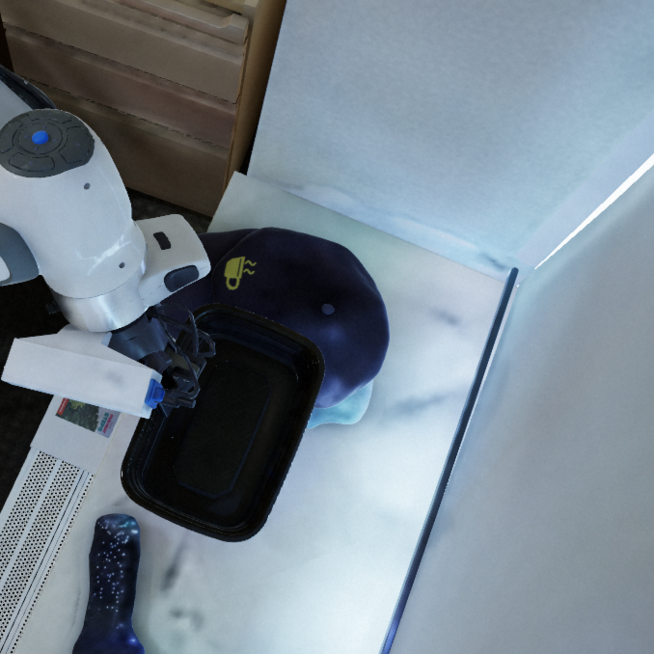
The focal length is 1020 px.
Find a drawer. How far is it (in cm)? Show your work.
Location: (107, 73)
Opposite edges: (9, 52), (236, 122)
Size in pixels = sqrt((236 - 9)^2 + (122 - 52)^2) = 238 px
Actual size: about 39.2 cm
Distance = focal length * actual size / size in pixels = 1020 * 39.2 / 238 = 168.0 cm
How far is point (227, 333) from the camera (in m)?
1.06
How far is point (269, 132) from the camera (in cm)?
114.3
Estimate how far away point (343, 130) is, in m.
1.08
